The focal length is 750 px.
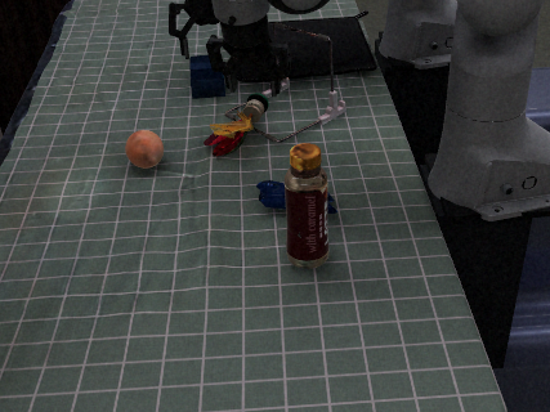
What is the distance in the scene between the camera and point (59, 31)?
5.659 feet

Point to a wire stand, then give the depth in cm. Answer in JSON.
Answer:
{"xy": [327, 117], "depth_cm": 132.6}

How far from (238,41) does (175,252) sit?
0.352 metres

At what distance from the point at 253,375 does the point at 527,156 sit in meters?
0.503

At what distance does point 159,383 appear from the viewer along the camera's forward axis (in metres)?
0.864

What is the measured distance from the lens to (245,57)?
4.023ft

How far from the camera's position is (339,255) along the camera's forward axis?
40.68 inches

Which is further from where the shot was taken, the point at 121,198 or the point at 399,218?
the point at 121,198

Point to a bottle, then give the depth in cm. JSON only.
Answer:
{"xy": [309, 241], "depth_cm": 98.2}

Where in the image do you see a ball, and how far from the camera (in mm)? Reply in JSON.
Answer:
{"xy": [144, 146], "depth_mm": 1199}

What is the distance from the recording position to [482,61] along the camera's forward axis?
38.96 inches

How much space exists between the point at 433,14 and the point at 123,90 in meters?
0.621

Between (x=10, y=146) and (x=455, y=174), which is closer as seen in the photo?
(x=455, y=174)

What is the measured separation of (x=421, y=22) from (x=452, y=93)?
0.454 meters

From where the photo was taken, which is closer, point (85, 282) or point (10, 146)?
point (85, 282)

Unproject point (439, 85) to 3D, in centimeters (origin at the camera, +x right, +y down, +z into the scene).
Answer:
(33.6, -24.6, 153.1)

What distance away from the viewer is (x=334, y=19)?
169.4 centimetres

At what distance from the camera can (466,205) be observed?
3.591ft

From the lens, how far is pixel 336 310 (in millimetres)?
946

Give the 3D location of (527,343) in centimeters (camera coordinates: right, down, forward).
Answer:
(45.4, 24.6, 134.8)
